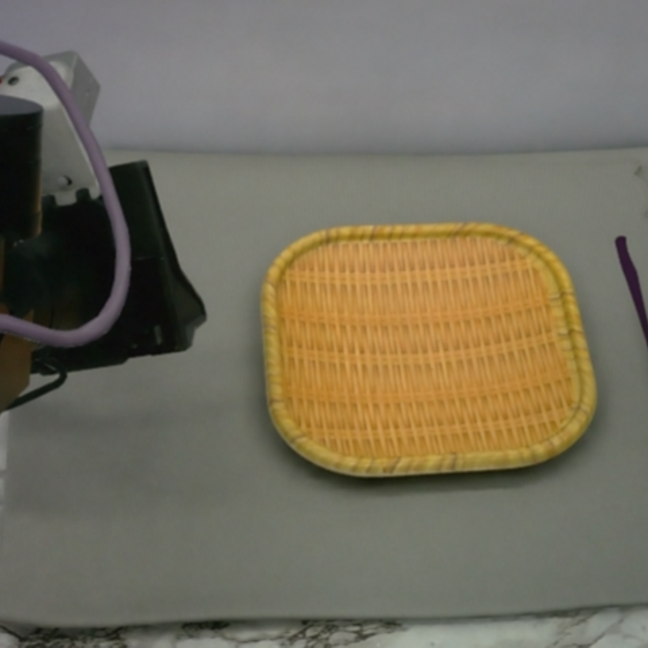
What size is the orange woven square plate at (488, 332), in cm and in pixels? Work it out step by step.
Real size ≈ 19.9 cm
Edges: (264, 357), (584, 337)
Size in the image = √((584 - 264)² + (357 - 337)²) = 321 px
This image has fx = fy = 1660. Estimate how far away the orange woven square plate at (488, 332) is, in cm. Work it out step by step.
Depth = focal length × real size / size in the image = 1660 × 19.9 / 321 = 102.9 cm
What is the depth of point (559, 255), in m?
1.127
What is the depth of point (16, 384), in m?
0.717
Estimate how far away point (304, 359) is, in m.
1.022
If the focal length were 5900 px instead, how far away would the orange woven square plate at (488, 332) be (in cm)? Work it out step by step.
Depth = focal length × real size / size in the image = 5900 × 19.9 / 321 = 365.8 cm
